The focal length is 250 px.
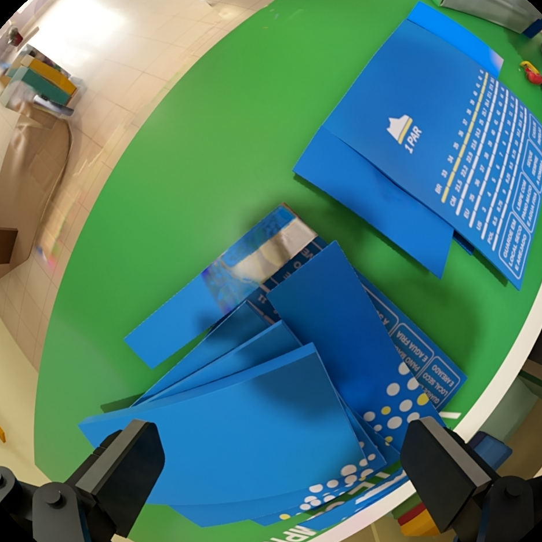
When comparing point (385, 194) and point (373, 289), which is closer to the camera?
point (385, 194)

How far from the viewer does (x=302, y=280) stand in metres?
0.21

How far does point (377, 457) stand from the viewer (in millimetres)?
214

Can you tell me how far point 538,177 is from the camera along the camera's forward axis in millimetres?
189

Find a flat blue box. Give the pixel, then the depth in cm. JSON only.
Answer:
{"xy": [440, 181], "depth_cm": 20.9}

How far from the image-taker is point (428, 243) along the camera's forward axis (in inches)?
7.97

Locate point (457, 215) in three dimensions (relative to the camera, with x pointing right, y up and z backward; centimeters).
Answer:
(19.0, 5.6, -20.4)

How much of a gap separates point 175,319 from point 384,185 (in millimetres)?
231

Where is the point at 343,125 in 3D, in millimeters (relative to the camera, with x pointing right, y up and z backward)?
(67, 136, -202)

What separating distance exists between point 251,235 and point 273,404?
0.452 ft

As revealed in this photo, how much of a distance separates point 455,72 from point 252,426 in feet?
1.59

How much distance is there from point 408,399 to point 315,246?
0.19m

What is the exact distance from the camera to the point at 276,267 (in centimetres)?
20.6

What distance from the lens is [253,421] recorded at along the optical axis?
184 millimetres

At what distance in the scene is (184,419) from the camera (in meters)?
0.19

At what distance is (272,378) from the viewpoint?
0.18 metres
